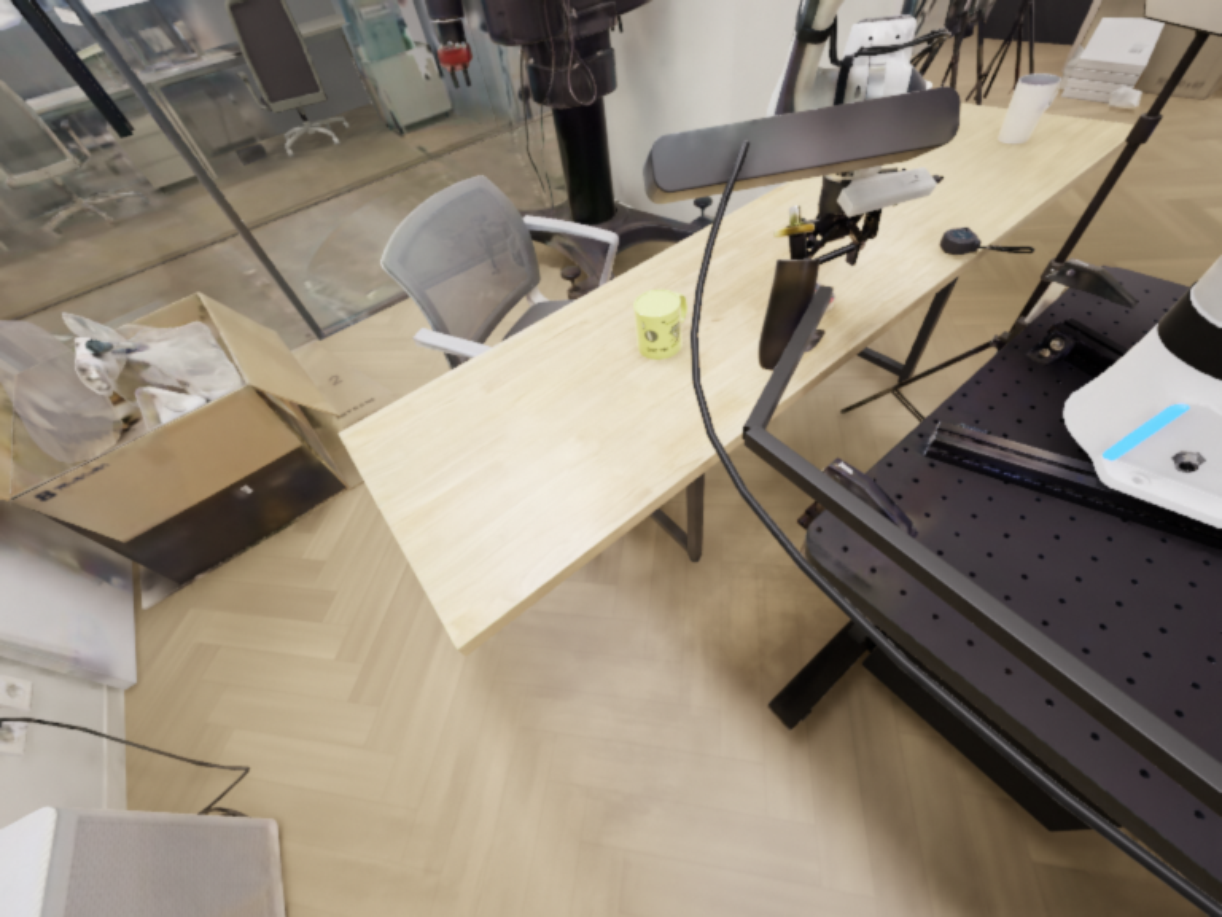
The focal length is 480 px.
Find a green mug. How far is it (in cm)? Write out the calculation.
Location: (657, 322)
Endpoints: (660, 289), (660, 359)
Size in the image = 359 - 289 = 70 px
True size ≈ 12.3 cm
Depth = focal length × true size / size in the image = 480 × 12.3 / 70 = 84.3 cm
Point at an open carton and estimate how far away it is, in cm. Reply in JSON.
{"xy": [188, 411], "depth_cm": 130.7}
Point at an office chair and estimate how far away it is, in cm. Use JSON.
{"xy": [486, 263], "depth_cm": 127.0}
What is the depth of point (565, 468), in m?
0.764
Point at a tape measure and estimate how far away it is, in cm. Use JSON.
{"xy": [971, 241], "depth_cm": 94.0}
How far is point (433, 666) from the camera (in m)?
1.278
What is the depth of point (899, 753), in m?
1.025
